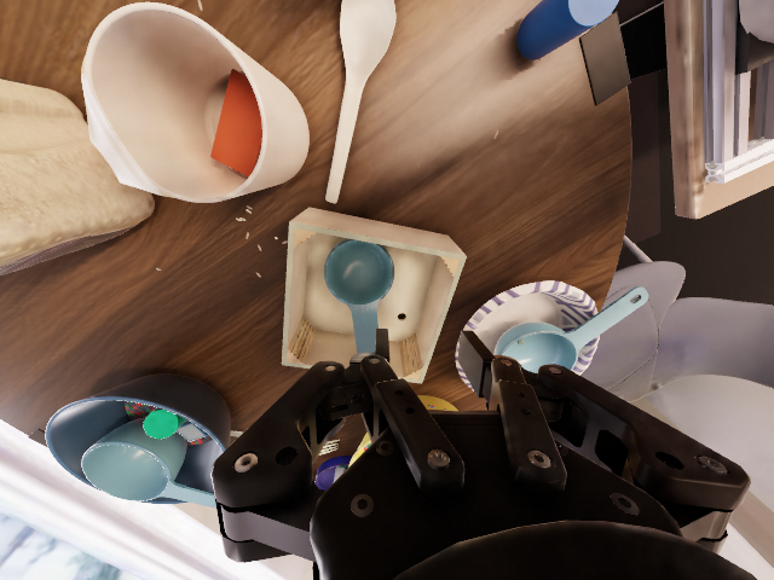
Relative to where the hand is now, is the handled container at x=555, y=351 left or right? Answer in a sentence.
In the photo, the handled container at x=555, y=351 is found to the right of the gripper.
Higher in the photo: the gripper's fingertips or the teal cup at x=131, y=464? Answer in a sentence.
The gripper's fingertips are higher in the photo.
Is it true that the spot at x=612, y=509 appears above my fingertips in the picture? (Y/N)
N.
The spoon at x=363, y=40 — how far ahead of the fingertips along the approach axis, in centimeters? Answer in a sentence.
For the fingertips to be even with the spoon at x=363, y=40, the arm must advance 8.1 cm.
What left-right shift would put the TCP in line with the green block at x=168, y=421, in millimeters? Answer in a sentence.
Relative to the jaws, the side-to-side position of the green block at x=168, y=421 is 230 mm left.
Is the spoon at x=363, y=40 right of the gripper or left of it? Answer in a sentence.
The lateral correction needed for the spoon at x=363, y=40 is to the left.
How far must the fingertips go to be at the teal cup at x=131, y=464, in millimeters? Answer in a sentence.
Measured from the fingertips, the teal cup at x=131, y=464 is 410 mm away.
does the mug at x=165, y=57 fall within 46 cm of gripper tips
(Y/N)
Y.
